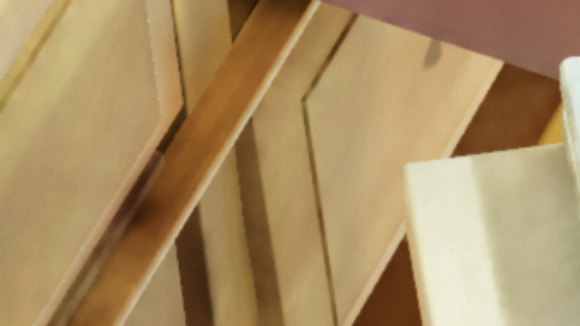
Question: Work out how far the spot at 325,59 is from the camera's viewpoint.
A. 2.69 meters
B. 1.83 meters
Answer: B

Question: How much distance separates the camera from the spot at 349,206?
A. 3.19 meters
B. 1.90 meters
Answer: B

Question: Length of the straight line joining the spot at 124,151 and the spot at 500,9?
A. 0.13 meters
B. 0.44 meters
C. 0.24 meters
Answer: A

